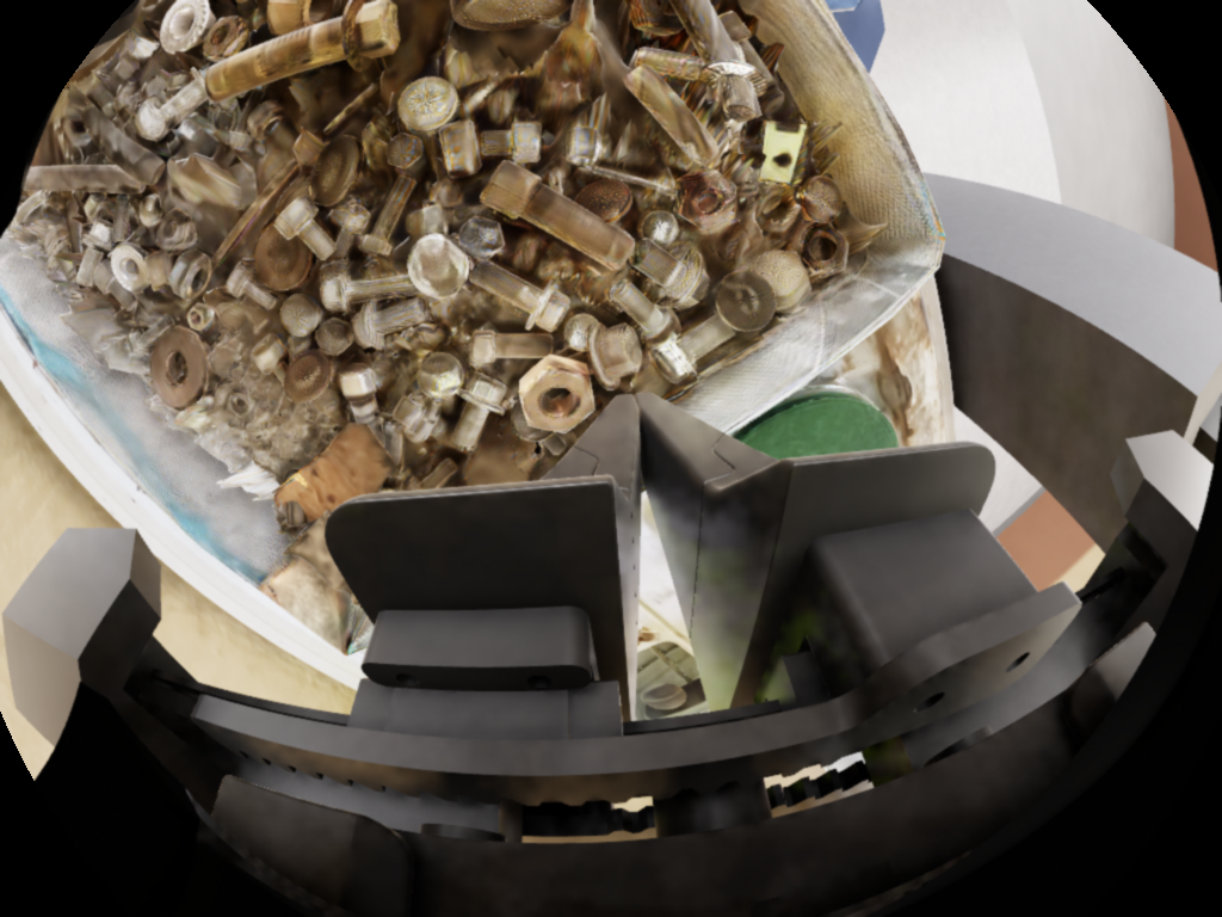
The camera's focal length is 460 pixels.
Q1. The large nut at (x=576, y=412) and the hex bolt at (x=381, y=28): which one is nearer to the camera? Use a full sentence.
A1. Comparing the large nut at (x=576, y=412) with the hex bolt at (x=381, y=28), the nearer to the camera is the hex bolt.

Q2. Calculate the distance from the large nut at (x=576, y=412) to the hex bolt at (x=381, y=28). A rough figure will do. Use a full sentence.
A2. The distance of the large nut at (x=576, y=412) from the hex bolt at (x=381, y=28) is about 4 inches.

